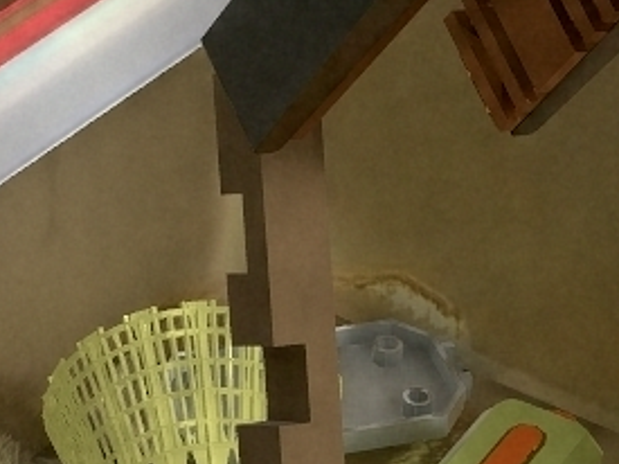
dist pixel (149, 93) to the yellow shuttlecock @ (250, 402):
7.5 cm
lens-to-notched wooden stick @ (286, 275) distance:
47.2 cm
real distance the notched wooden stick @ (286, 275) to pixel (253, 206):
0.9 cm
the yellow shuttlecock @ (250, 402) depth from viewpoint:
77.8 cm
pixel (293, 34)–pixel (611, 46) distance:
4.3 cm
